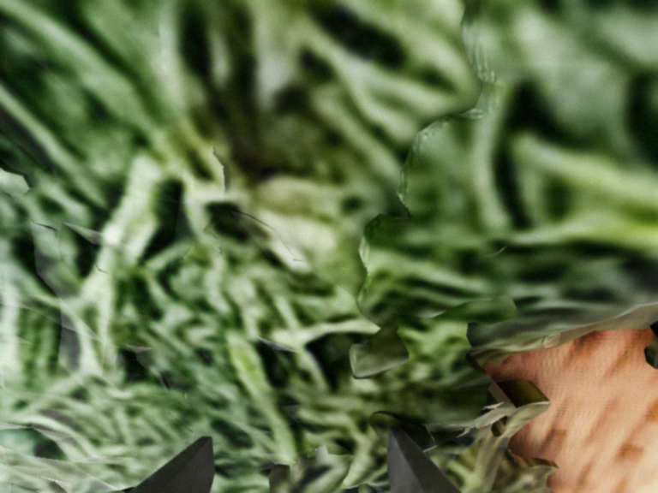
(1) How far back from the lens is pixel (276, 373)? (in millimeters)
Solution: 77 mm.
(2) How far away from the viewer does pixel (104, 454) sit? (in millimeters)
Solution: 88 mm.
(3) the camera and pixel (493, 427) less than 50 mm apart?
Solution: Nope.
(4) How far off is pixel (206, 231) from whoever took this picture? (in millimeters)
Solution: 63 mm.
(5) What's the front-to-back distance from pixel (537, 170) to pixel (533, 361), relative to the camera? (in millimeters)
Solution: 41 mm.
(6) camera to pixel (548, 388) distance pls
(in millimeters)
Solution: 85 mm.
